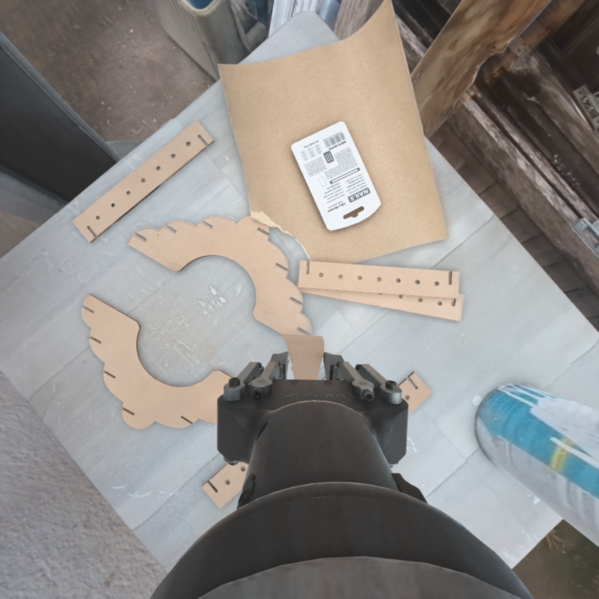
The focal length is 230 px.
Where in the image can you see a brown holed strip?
(408, 305)

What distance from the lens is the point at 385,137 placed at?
0.949 ft

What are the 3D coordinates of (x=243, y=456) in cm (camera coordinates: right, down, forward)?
(-2.3, 6.6, 9.8)

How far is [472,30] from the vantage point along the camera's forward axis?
0.38 meters

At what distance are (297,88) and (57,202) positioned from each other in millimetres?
466

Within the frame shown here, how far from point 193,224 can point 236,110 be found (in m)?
0.15

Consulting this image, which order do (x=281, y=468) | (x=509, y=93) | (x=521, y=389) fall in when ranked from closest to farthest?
(x=281, y=468), (x=521, y=389), (x=509, y=93)

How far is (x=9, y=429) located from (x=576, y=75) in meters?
1.25

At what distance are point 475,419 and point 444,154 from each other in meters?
0.58

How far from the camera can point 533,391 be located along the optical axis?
0.866ft

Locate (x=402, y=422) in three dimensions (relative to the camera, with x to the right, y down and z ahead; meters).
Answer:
(0.047, 0.056, 0.106)

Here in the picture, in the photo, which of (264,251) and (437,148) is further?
(437,148)

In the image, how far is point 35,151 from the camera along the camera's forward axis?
0.36 metres

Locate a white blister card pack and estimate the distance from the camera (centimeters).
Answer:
[339,160], 28.2 centimeters

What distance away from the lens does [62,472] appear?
48.6 centimetres

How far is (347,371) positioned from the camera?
0.14 m

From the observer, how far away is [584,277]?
1.598 feet

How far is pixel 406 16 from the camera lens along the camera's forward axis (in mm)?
464

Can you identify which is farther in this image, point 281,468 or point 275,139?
point 275,139

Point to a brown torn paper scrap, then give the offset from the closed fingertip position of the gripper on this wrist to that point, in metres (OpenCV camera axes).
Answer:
(312,346), offset (0.006, -0.010, -0.011)
